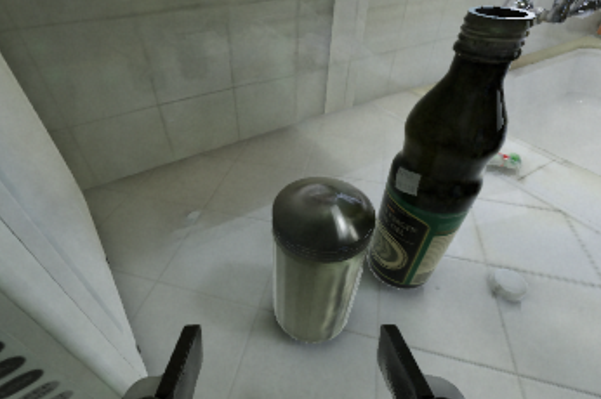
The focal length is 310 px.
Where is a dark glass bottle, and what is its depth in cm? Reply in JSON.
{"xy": [414, 196], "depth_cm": 22.8}
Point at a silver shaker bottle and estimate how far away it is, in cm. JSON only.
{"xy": [318, 314], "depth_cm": 23.0}
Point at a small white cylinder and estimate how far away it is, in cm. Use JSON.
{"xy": [516, 285], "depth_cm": 29.4}
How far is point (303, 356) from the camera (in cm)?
25.9
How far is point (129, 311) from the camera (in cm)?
29.1
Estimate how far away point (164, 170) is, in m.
0.45
